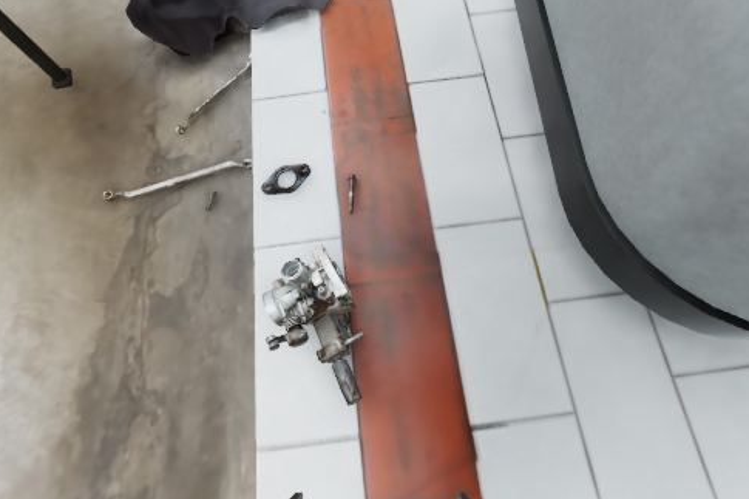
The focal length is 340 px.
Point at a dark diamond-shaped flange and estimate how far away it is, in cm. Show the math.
Pixel: (271, 181)
Endpoints: (271, 194), (301, 163)
Apparent size = √((301 - 271)² + (194 - 163)²) = 43 px
Real size ≈ 5.3 cm
Depth = focal length × real size / apparent size = 340 × 5.3 / 43 = 41.9 cm
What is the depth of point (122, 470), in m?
0.359
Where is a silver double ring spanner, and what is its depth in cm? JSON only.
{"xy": [240, 76], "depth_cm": 50.0}
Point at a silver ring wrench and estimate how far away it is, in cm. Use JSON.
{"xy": [235, 166], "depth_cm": 45.2}
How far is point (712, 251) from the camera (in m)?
0.218
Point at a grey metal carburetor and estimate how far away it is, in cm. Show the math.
Pixel: (325, 288)
Endpoints: (283, 265), (350, 406)
Apparent size = √((350 - 283)² + (406 - 265)²) = 156 px
Real size ≈ 13.6 cm
Depth = focal length × real size / apparent size = 340 × 13.6 / 156 = 29.6 cm
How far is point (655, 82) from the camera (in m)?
0.215
